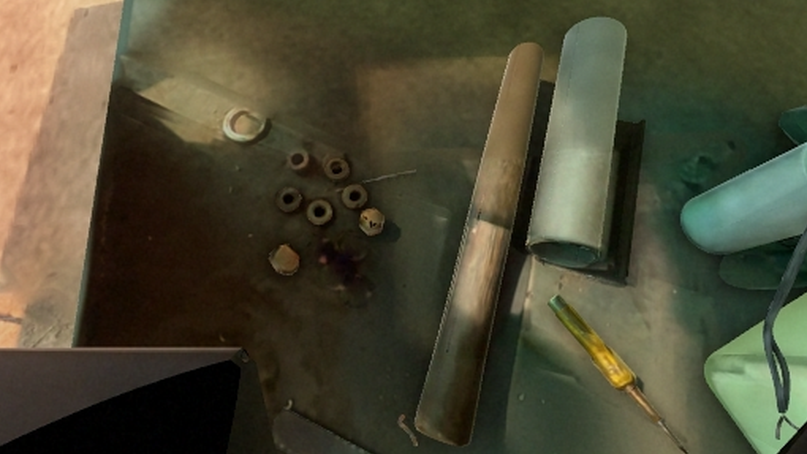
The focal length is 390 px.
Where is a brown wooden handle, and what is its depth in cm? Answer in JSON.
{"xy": [461, 326], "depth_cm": 24.7}
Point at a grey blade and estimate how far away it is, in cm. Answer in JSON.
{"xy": [307, 432], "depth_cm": 26.0}
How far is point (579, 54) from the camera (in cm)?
29.8
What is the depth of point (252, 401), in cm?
1.7
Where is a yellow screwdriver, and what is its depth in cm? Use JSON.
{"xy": [617, 378], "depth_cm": 25.5}
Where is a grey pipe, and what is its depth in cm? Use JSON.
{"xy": [579, 97], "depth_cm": 28.3}
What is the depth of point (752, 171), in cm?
24.8
